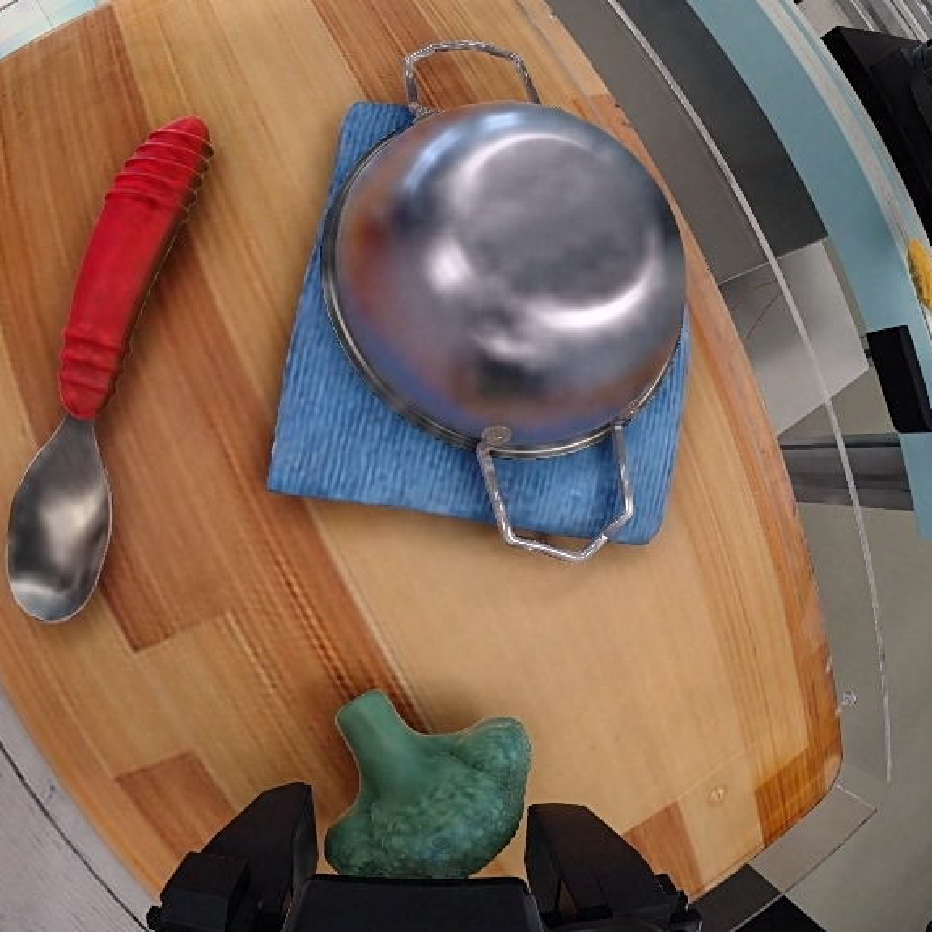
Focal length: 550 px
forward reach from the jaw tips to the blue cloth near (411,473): 0.9 cm
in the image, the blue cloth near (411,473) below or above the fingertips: above
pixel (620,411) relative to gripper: right by 4.8 cm, then up by 10.2 cm, then forward by 0.7 cm
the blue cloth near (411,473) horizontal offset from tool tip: left by 0.2 cm
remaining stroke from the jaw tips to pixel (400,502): 0.9 cm
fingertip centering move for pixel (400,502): left by 0.5 cm, then up by 8.1 cm
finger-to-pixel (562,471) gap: 9.6 cm
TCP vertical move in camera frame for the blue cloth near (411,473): up
